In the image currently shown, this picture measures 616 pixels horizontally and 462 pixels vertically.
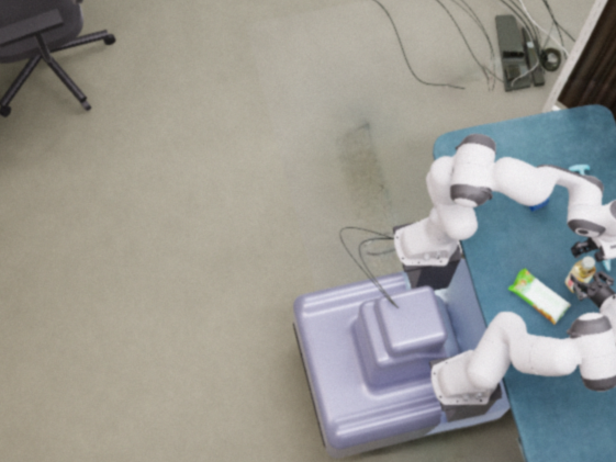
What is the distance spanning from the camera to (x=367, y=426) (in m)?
3.49

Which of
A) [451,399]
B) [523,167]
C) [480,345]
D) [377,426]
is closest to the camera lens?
[523,167]

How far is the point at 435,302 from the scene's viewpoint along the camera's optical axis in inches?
129.72

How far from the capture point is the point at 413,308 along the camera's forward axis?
3.28m

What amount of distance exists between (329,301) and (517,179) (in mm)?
1178

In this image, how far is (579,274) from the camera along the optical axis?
3.21 meters

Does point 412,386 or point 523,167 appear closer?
point 523,167

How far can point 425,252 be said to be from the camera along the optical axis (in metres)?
3.31

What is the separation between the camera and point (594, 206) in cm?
284.1

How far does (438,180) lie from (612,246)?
58.5 cm

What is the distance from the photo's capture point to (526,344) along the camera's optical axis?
107.76 inches

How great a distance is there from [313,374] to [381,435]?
1.099ft

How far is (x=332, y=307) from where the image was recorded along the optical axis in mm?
3677

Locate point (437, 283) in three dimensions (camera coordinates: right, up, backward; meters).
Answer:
(0.488, -0.198, -3.618)

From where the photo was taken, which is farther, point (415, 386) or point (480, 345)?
point (415, 386)

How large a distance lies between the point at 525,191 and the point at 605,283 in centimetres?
67.9

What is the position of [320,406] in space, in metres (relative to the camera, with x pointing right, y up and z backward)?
(0.045, -0.650, -3.560)

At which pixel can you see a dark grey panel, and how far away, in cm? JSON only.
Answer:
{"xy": [505, 33], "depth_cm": 459.7}
